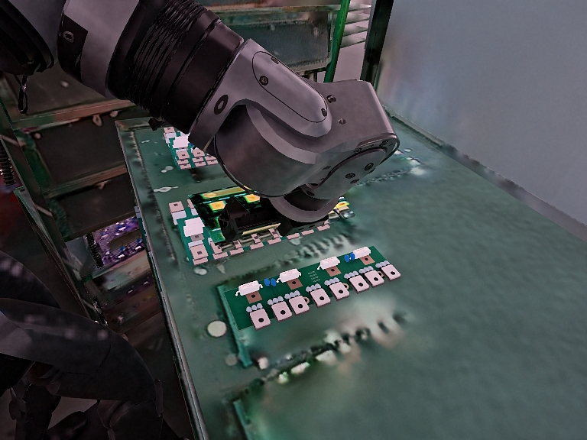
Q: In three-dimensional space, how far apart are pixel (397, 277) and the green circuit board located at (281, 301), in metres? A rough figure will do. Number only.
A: 0.13
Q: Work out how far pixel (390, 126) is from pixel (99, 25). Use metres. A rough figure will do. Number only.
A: 0.15
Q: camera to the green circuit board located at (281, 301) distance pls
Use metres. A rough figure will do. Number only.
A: 0.34
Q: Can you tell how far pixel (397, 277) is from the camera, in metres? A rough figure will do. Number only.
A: 0.38
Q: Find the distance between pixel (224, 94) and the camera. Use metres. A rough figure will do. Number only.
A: 0.15
